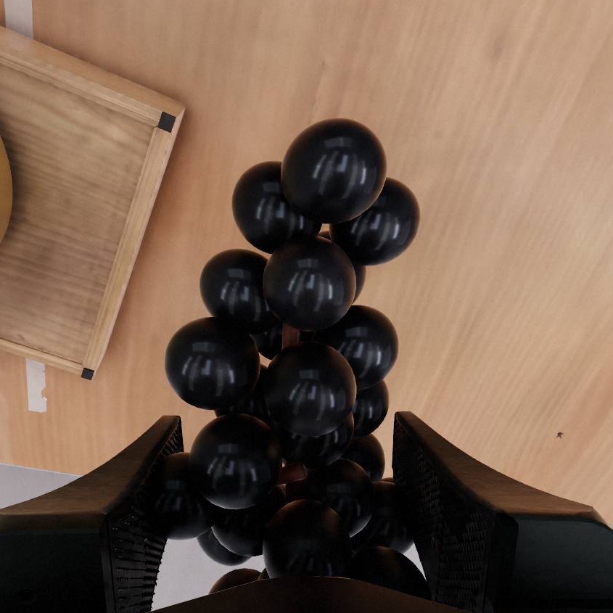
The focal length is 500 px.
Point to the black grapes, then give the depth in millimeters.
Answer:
[311,372], 103 millimeters

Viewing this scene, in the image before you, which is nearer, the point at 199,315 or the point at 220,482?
the point at 220,482

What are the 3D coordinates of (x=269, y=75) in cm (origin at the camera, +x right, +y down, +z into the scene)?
(-1.7, -10.3, 21.7)

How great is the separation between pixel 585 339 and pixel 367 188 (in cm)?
26.1

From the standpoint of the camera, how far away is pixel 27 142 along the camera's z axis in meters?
0.208

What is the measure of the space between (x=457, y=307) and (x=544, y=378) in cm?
8.0

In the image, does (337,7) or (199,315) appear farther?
(199,315)

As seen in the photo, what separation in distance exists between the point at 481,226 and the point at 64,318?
22.3 centimetres

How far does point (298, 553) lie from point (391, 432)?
243mm

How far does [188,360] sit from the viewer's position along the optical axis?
10.8cm

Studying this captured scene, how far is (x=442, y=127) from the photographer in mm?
234

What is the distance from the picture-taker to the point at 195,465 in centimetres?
10.9

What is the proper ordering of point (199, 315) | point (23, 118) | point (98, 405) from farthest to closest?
point (98, 405)
point (199, 315)
point (23, 118)

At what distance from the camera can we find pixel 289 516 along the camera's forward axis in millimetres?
117

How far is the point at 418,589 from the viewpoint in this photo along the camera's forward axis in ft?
0.374

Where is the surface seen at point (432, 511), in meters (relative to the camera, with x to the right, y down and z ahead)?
(0.030, 0.050, 0.129)

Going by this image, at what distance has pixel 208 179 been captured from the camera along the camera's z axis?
24.3 centimetres

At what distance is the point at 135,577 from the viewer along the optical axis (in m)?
0.109
